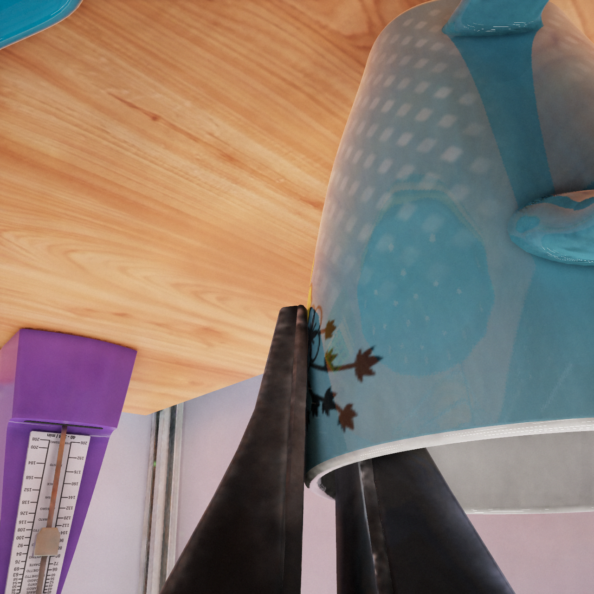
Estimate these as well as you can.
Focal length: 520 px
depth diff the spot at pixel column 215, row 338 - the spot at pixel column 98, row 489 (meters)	-0.179
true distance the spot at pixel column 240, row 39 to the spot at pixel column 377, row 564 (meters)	0.170
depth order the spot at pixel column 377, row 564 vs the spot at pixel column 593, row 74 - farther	spot at pixel column 593, row 74
